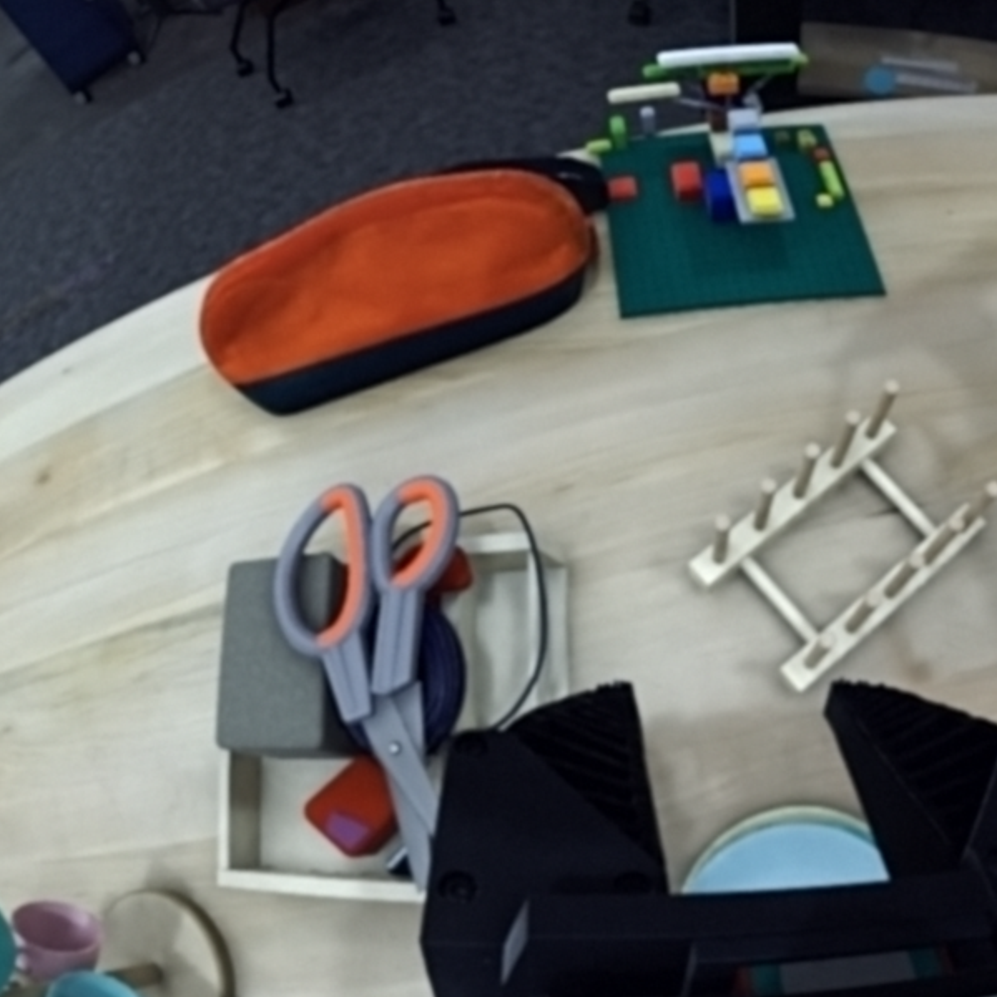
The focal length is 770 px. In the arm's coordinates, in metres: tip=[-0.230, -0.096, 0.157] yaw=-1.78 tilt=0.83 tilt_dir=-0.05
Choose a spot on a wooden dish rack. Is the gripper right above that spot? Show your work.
Wooden dish rack: at (798, 496)
Where the gripper would land: (721, 735)
Offset right in the picture ~ 0.043 m
Offset up in the picture ~ 0.112 m
Picture right, in the arm's axes = (cos(yaw), sin(yaw)) = (cos(-1.78), sin(-1.78)) = (-0.208, -0.978)
Picture up, in the arm's axes = (-sin(yaw), cos(yaw)) = (0.978, -0.208)
Move = offset right * picture right + offset up * picture up = 0.043 * (-0.208, -0.978) + 0.112 * (0.978, -0.208) = (0.101, -0.065) m
Target = tip + move = (-0.230, -0.096) + (0.101, -0.065) = (-0.129, -0.161) m
Distance to move = sqrt(0.101**2 + (-0.065)**2) = 0.120 m
Lined up (within 0.02 m)? 0.120 >= 0.02, so no
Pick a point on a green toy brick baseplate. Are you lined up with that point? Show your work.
Green toy brick baseplate: at (773, 206)
Where the gripper would land: (721, 735)
Offset right in the picture ~ 0.043 m
Offset up in the picture ~ 0.260 m
Picture right, in the arm's axes = (cos(yaw), sin(yaw)) = (cos(-1.78), sin(-1.78)) = (-0.208, -0.978)
Picture up, in the arm's axes = (-sin(yaw), cos(yaw)) = (0.978, -0.208)
Move = offset right * picture right + offset up * picture up = 0.043 * (-0.208, -0.978) + 0.260 * (0.978, -0.208) = (0.245, -0.096) m
Target = tip + move = (-0.230, -0.096) + (0.245, -0.096) = (0.015, -0.192) m
Distance to move = sqrt(0.245**2 + (-0.096)**2) = 0.263 m
Lined up (within 0.02 m)? 0.263 >= 0.02, so no
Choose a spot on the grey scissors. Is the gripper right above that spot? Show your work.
Grey scissors: at (381, 710)
Where the gripper would land: (721, 735)
Offset right in the picture ~ -0.140 m
Offset up in the picture ~ 0.005 m
Picture right, in the arm's axes = (cos(yaw), sin(yaw)) = (cos(-1.78), sin(-1.78)) = (-0.208, -0.978)
Picture up, in the arm's axes = (-sin(yaw), cos(yaw)) = (0.978, -0.208)
Move = offset right * picture right + offset up * picture up = -0.140 * (-0.208, -0.978) + 0.005 * (0.978, -0.208) = (0.034, 0.136) m
Target = tip + move = (-0.230, -0.096) + (0.034, 0.136) = (-0.196, 0.040) m
Distance to move = sqrt(0.034**2 + 0.136**2) = 0.140 m
Lined up (within 0.02 m)? 0.140 >= 0.02, so no
